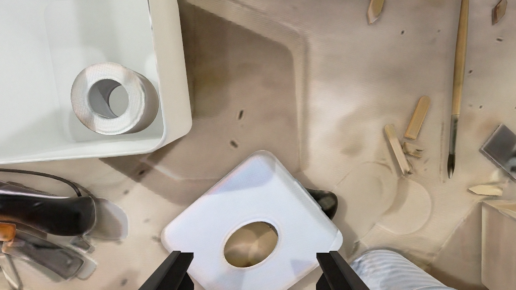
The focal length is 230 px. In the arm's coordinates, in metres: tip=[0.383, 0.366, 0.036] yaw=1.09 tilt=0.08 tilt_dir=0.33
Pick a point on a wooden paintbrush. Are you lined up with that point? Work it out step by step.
Wooden paintbrush: at (464, 29)
Going straight down, the gripper lands at: (252, 221)
Gap right in the picture ~ 0.192 m
Gap up in the picture ~ 0.168 m
Picture right, in the arm's axes = (cos(yaw), sin(yaw)) = (cos(1.09), sin(1.09)) = (0.462, 0.887)
Picture up, in the arm's axes = (-sin(yaw), cos(yaw)) = (-0.887, 0.462)
Move = gap right * picture right + gap up * picture up = 0.192 * (0.462, 0.887) + 0.168 * (-0.887, 0.462) = (-0.060, 0.248) m
Goal = tip + move = (0.383, 0.366) + (-0.060, 0.248) = (0.323, 0.614) m
Length of the move = sqrt((-0.060)**2 + 0.248**2) = 0.255 m
Lined up (within 0.02 m)? 0.255 >= 0.02, so no
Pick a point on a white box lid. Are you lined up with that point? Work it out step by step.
White box lid: at (279, 195)
Going straight down, the gripper lands at: (252, 221)
Gap right in the picture ~ 0.023 m
Gap up in the picture ~ 0.022 m
Picture right, in the arm's axes = (cos(yaw), sin(yaw)) = (cos(1.09), sin(1.09)) = (0.462, 0.887)
Picture up, in the arm's axes = (-sin(yaw), cos(yaw)) = (-0.887, 0.462)
Move = gap right * picture right + gap up * picture up = 0.023 * (0.462, 0.887) + 0.022 * (-0.887, 0.462) = (-0.009, 0.031) m
Goal = tip + move = (0.383, 0.366) + (-0.009, 0.031) = (0.374, 0.397) m
Length of the move = sqrt((-0.009)**2 + 0.031**2) = 0.032 m
Lined up (within 0.02 m)? 0.032 >= 0.02, so no
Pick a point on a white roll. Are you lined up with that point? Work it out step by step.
White roll: at (98, 82)
Going straight down, the gripper lands at: (252, 221)
Gap right in the picture ~ -0.115 m
Gap up in the picture ~ 0.115 m
Picture right, in the arm's axes = (cos(yaw), sin(yaw)) = (cos(1.09), sin(1.09)) = (0.462, 0.887)
Picture up, in the arm's axes = (-sin(yaw), cos(yaw)) = (-0.887, 0.462)
Move = gap right * picture right + gap up * picture up = -0.115 * (0.462, 0.887) + 0.115 * (-0.887, 0.462) = (-0.155, -0.049) m
Goal = tip + move = (0.383, 0.366) + (-0.155, -0.049) = (0.228, 0.317) m
Length of the move = sqrt((-0.155)**2 + (-0.049)**2) = 0.163 m
Lined up (within 0.02 m)? 0.163 >= 0.02, so no
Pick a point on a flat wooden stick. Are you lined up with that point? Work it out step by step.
Flat wooden stick: at (416, 115)
Going straight down, the gripper lands at: (252, 221)
Gap right in the picture ~ 0.158 m
Gap up in the picture ~ 0.091 m
Picture right, in the arm's axes = (cos(yaw), sin(yaw)) = (cos(1.09), sin(1.09)) = (0.462, 0.887)
Picture up, in the arm's axes = (-sin(yaw), cos(yaw)) = (-0.887, 0.462)
Move = gap right * picture right + gap up * picture up = 0.158 * (0.462, 0.887) + 0.091 * (-0.887, 0.462) = (-0.008, 0.182) m
Goal = tip + move = (0.383, 0.366) + (-0.008, 0.182) = (0.375, 0.548) m
Length of the move = sqrt((-0.008)**2 + 0.182**2) = 0.182 m
Lined up (within 0.02 m)? 0.182 >= 0.02, so no
